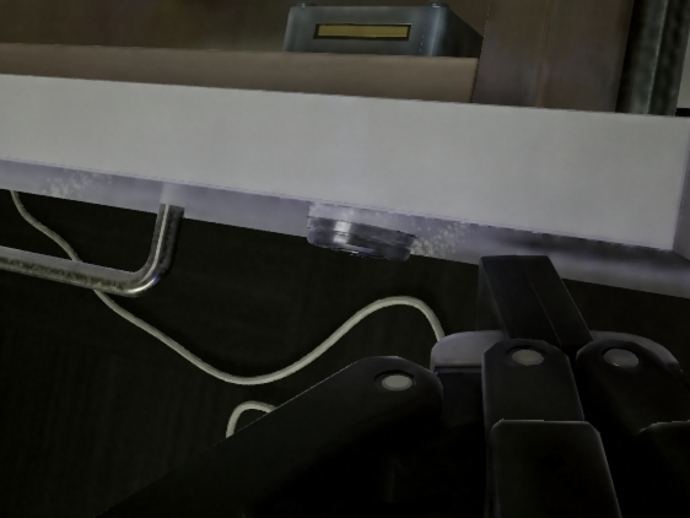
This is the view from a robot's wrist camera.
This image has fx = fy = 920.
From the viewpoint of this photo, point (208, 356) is 1.190 meters away.
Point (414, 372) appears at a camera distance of 0.120 meters.
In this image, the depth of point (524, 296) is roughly 0.148 meters.
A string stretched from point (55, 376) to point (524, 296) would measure 1.270 meters.
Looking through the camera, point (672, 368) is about 0.134 meters away.
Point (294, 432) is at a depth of 0.107 meters.
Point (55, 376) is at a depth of 1.327 meters.
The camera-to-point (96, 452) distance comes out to 1.270 meters.
